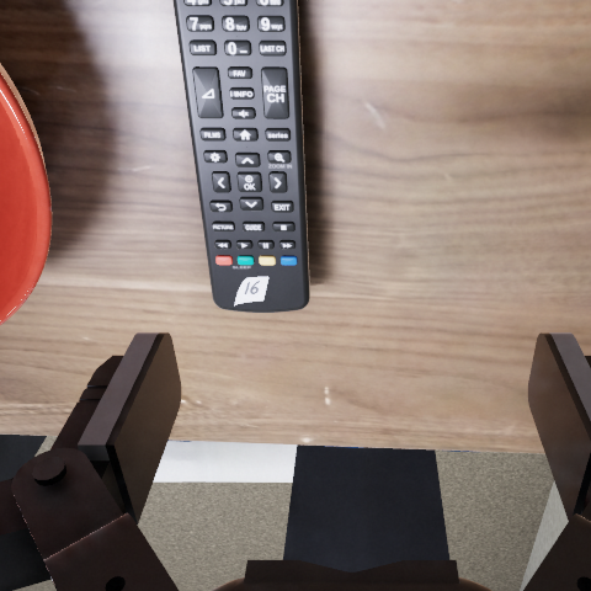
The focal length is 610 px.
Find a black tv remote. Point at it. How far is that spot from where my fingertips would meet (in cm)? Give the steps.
Where the fingertips would meet: pixel (354, 347), depth ≈ 15.1 cm
Black tv remote: pixel (264, 217), depth ≈ 25.7 cm
Forward = object depth − fingertip depth = 25.7 − 15.1 = 10.6 cm
Right of the fingertips ≈ -3.9 cm
Down from the fingertips ≈ -4.6 cm
Distance = √(forward² + right² + down²) = √(10.6² + (-3.9)² + (-4.6)²) = 12.2 cm
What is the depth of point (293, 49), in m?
0.224
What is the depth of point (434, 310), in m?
0.307
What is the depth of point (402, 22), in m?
0.236
